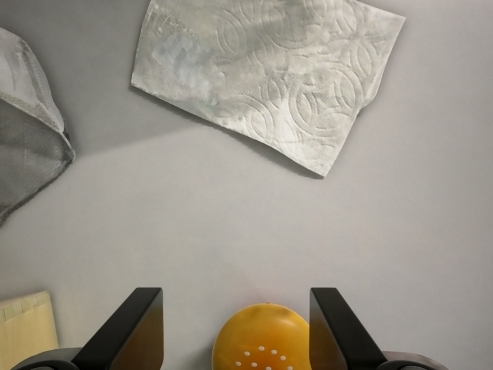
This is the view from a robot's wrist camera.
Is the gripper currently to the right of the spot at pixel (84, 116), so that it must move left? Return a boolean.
True
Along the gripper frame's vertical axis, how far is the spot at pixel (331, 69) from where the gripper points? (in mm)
Up by 118 mm
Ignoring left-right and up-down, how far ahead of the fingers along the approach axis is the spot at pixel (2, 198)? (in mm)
170 mm
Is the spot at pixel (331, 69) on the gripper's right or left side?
Right
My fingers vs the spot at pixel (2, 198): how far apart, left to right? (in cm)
Left by 19.1 cm
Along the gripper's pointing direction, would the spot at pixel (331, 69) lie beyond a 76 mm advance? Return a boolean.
True
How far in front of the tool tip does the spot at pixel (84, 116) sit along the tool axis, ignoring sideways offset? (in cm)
18.0 cm
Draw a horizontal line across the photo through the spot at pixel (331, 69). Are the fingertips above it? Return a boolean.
False
